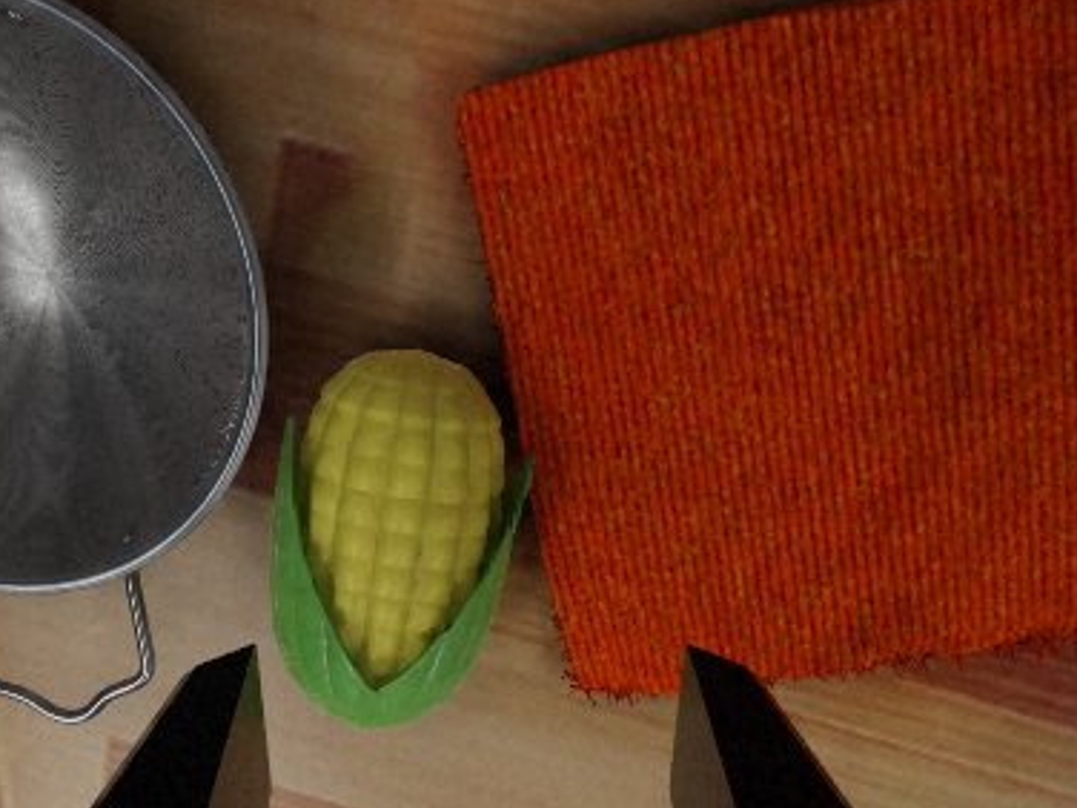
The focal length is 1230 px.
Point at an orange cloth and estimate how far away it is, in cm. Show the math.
Pixel: (877, 371)
Endpoints: (801, 8), (928, 658)
Apparent size = √((928 − 801)² + (658 − 8)²) = 662 px
Physical size ≈ 10.6 cm
Depth = focal length × physical size / apparent size = 1230 × 10.6 / 662 = 19.7 cm
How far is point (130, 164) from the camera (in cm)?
20.8
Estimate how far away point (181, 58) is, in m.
0.210
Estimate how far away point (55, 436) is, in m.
0.231
